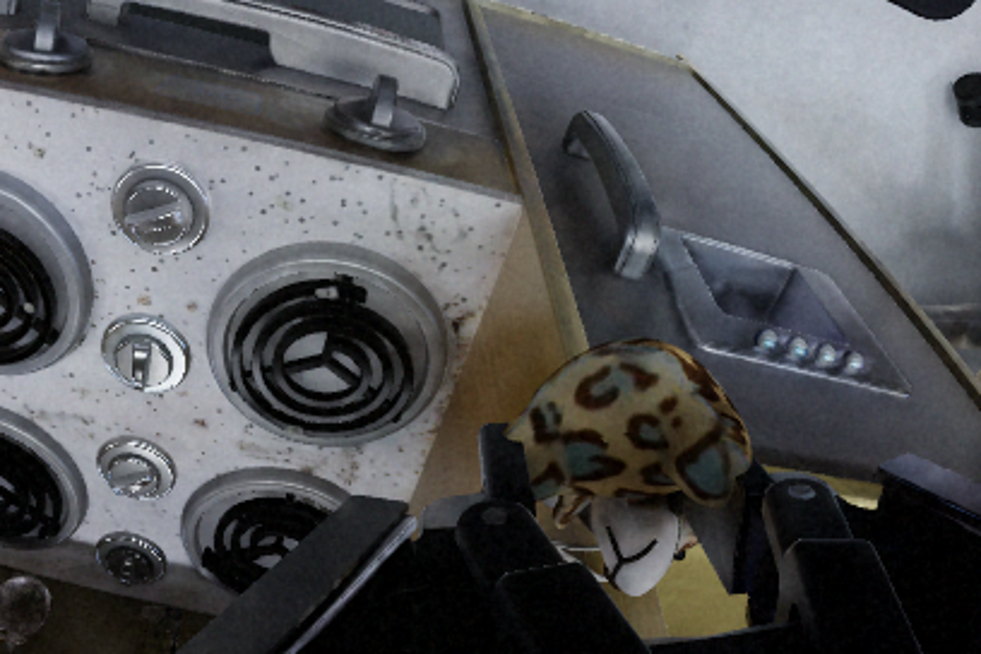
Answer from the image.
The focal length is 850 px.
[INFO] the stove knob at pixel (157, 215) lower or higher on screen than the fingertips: higher
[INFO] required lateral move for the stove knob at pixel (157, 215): left
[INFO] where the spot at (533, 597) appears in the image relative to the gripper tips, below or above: below
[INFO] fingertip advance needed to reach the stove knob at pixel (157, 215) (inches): 9.5
